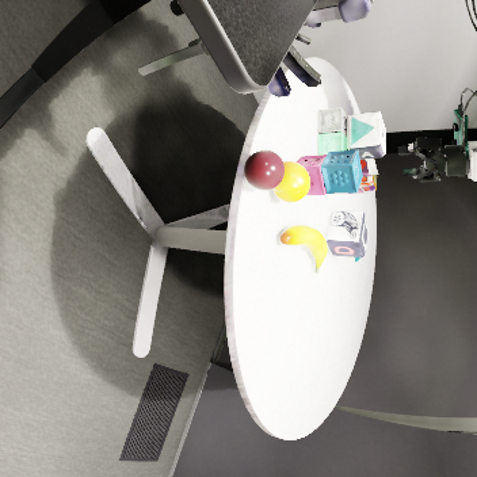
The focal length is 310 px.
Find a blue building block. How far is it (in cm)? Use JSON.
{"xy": [340, 163], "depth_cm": 47.9}
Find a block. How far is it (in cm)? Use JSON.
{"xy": [342, 233], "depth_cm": 64.2}
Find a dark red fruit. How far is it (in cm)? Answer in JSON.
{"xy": [267, 176], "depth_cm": 36.6}
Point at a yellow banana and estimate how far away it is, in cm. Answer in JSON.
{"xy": [306, 235], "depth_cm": 49.0}
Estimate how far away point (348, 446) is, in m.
0.891
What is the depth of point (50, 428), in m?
0.617
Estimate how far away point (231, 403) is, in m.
1.180
